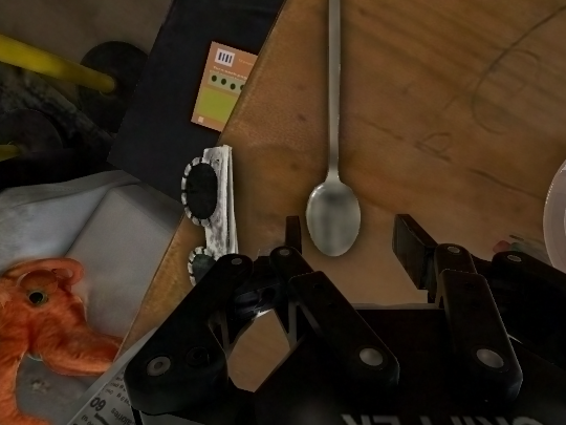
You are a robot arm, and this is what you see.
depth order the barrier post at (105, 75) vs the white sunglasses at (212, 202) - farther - the barrier post
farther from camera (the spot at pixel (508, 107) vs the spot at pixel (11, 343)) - the spot at pixel (11, 343)
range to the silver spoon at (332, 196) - 206mm
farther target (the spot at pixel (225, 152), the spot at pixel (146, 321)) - the spot at pixel (146, 321)
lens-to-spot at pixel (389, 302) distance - 217mm
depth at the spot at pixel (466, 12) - 179mm
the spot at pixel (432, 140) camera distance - 194mm
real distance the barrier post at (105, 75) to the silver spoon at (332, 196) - 1174mm
